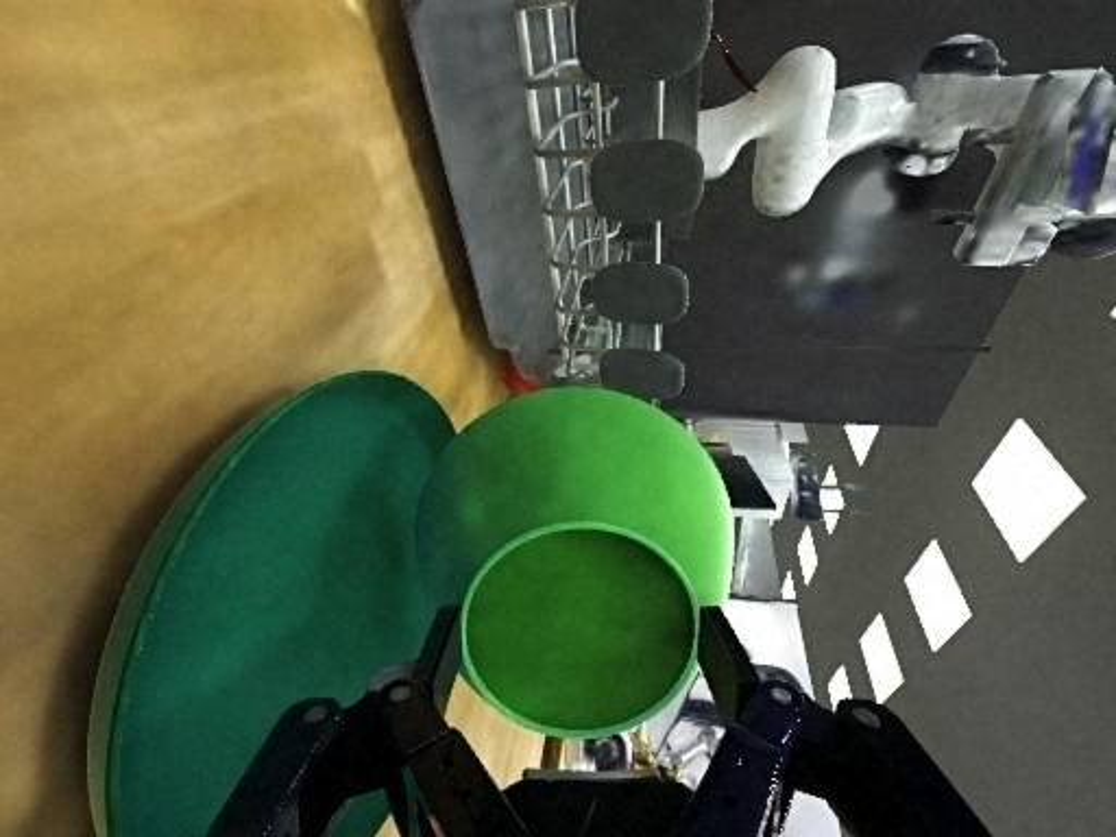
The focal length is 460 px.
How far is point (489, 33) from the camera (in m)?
0.259
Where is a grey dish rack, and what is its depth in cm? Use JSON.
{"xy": [511, 192], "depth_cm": 30.5}
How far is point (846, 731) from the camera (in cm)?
10.7
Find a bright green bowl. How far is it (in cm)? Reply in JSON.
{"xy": [622, 495], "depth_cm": 16.1}
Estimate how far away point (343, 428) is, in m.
0.183
